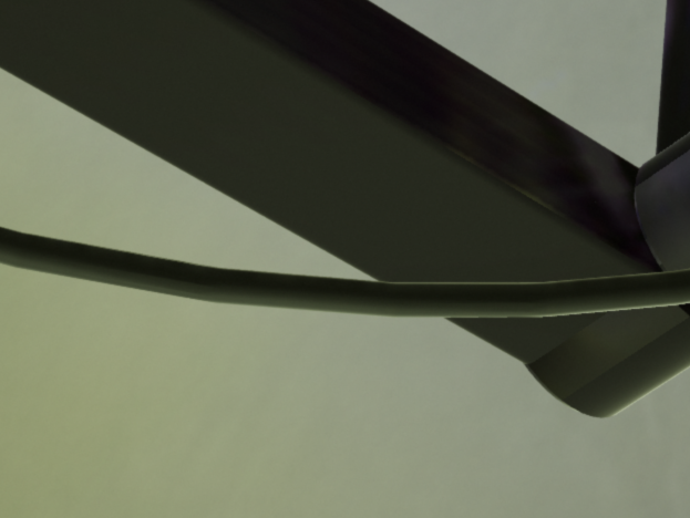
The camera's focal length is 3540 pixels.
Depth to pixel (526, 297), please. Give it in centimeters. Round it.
Pixel (526, 297) is at a depth of 39 cm.
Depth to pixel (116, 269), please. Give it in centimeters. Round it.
Pixel (116, 269) is at a depth of 37 cm.
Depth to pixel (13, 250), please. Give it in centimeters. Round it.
Pixel (13, 250) is at a depth of 37 cm.
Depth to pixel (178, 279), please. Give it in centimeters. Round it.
Pixel (178, 279) is at a depth of 37 cm.
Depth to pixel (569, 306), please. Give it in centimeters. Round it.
Pixel (569, 306) is at a depth of 39 cm.
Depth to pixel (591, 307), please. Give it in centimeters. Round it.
Pixel (591, 307) is at a depth of 39 cm.
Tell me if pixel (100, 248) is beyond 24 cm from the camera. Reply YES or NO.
YES
